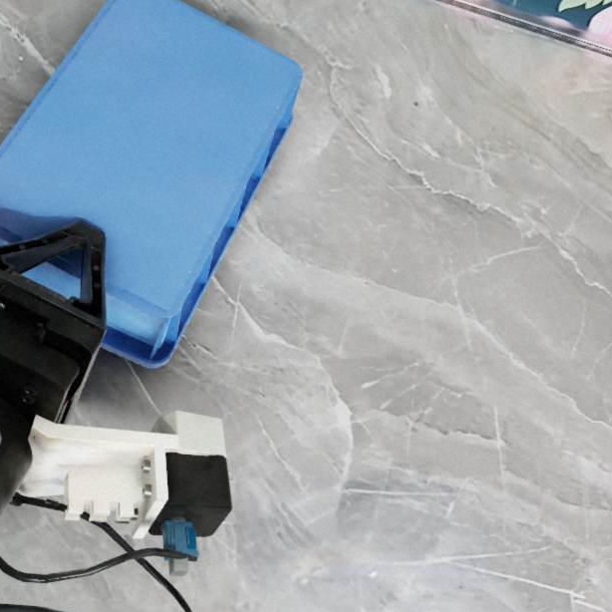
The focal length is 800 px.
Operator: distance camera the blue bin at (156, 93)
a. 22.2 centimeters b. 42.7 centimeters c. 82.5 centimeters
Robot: b
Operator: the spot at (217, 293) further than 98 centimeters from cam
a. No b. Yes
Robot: a
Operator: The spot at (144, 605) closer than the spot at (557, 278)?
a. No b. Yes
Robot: b
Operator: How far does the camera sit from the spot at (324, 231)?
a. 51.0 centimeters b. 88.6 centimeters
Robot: a
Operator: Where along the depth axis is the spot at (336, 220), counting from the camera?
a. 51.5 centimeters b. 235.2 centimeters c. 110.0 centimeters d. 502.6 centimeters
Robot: a
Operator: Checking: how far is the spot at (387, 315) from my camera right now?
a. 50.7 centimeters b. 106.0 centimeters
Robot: a
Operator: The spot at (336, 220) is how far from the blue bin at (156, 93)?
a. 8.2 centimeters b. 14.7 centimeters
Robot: b
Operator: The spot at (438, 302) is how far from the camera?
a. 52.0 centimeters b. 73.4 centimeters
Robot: a
